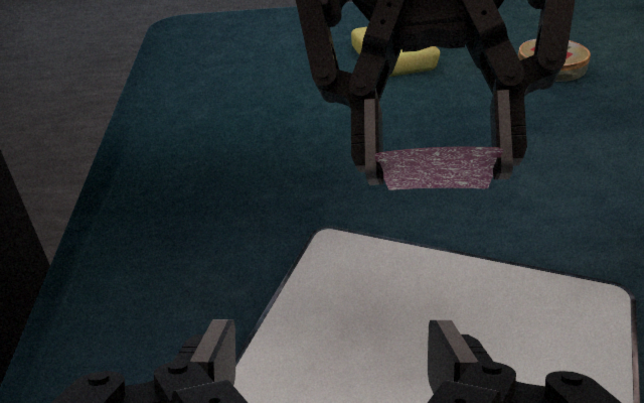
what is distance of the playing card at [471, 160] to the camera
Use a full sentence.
In this image, the depth of the playing card at [471, 160] is roughly 10.9 inches.
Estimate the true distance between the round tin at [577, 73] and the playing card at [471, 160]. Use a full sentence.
A straight line from the round tin at [577, 73] to the playing card at [471, 160] would be 16.7 inches long.
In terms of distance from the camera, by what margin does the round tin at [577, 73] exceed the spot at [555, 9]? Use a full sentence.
Along the optical axis, the round tin at [577, 73] is offset behind the spot at [555, 9] by 14.2 inches.
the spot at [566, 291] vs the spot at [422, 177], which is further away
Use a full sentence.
Between the spot at [566, 291] and the spot at [422, 177], the one lying at greater depth is the spot at [566, 291].
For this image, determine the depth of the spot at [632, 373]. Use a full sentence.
In this image, the depth of the spot at [632, 373] is roughly 13.4 inches.
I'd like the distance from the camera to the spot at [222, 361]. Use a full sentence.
Seen from the camera, the spot at [222, 361] lies at a depth of 6.9 inches.
